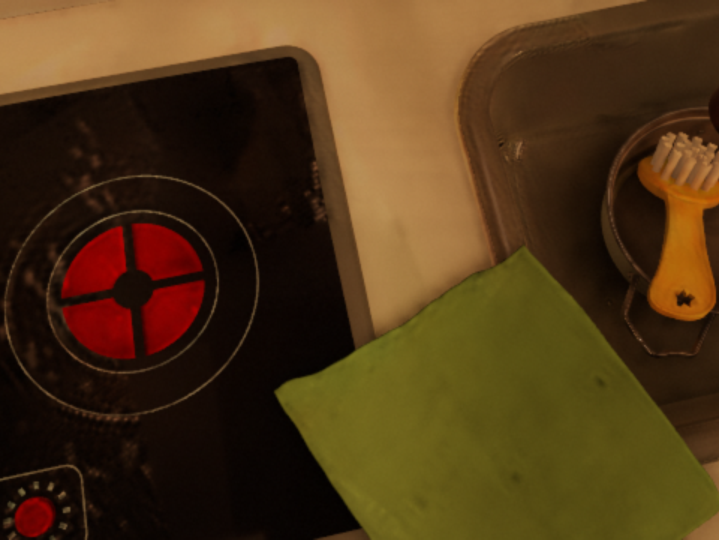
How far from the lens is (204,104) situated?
0.837 feet

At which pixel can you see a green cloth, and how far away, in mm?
(502,408), 215 mm

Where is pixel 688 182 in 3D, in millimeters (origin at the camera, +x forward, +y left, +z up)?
(283, -152, 40)

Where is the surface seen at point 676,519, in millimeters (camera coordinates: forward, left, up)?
(204, -105, -83)

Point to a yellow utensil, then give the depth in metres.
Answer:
(659, 173), 0.287 metres

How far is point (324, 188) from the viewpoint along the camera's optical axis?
0.243 metres

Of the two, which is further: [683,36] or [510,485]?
[683,36]

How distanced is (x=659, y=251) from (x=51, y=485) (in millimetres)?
271

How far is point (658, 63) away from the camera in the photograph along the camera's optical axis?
0.281 meters

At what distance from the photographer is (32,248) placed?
0.793 ft

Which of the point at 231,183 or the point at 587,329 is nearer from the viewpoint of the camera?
the point at 587,329

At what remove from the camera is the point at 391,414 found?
216 millimetres

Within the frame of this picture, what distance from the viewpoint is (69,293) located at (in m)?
0.236

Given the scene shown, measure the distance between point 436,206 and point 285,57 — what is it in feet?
0.286

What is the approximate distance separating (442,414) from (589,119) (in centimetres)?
18.2

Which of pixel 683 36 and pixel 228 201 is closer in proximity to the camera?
pixel 228 201

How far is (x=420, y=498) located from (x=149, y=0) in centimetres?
22.9

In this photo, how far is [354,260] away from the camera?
0.235 m

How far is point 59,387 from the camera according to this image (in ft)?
0.745
